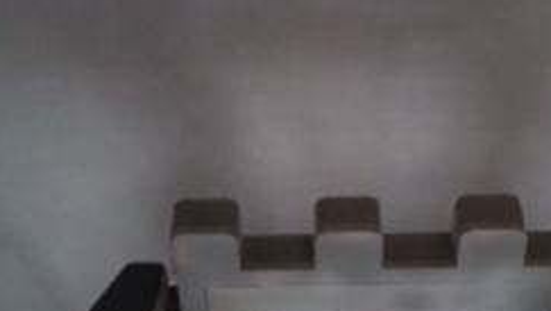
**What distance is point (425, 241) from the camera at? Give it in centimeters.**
about 11.9 cm

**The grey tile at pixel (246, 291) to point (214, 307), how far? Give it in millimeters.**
about 4 mm

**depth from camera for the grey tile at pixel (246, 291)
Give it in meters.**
about 0.121 m

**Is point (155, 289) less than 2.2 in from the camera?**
nope

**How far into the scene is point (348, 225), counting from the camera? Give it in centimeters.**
about 11.3 cm

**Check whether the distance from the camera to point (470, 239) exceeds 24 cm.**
nope

